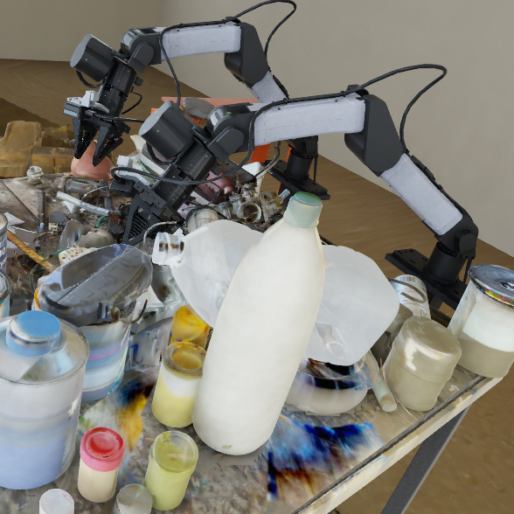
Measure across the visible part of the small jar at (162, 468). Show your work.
True size ≈ 4.1 cm
Edge pixels: (148, 463), (189, 477)
Size in the image = √((189 - 148)² + (477 - 463)²) = 43 px
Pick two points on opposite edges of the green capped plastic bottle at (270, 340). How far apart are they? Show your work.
True size ≈ 9.5 cm
Edge pixels: (215, 320), (304, 352)
Size in the image = √((304 - 215)² + (352 - 320)²) = 95 px
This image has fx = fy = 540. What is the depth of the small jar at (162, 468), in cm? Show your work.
Depth = focal length · true size / size in the image = 540 · 4.1 / 43 = 51.5 cm
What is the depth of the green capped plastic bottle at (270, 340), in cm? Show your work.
Depth = focal length · true size / size in the image = 540 · 9.5 / 95 = 54.0 cm
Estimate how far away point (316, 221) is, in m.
0.51
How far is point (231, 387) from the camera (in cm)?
56.5
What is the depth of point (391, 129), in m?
0.86
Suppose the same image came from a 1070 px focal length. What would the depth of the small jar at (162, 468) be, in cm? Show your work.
Depth = focal length · true size / size in the image = 1070 · 4.1 / 43 = 102.0 cm
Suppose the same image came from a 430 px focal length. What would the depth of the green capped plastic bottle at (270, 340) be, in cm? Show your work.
Depth = focal length · true size / size in the image = 430 · 9.5 / 95 = 43.0 cm
